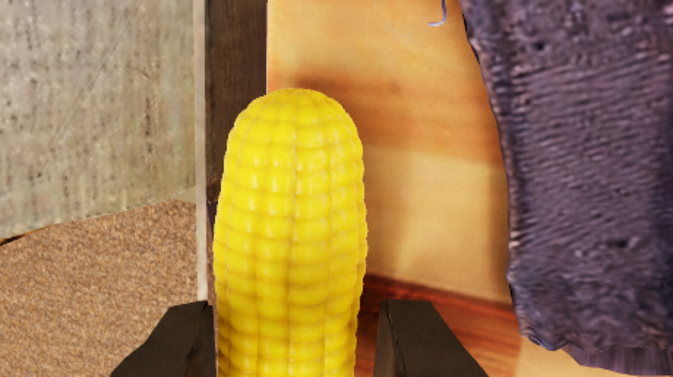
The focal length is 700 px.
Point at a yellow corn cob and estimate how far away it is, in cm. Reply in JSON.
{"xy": [294, 164], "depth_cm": 13.2}
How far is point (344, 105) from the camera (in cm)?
15.4
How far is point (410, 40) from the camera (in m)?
0.143
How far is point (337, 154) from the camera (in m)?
0.134
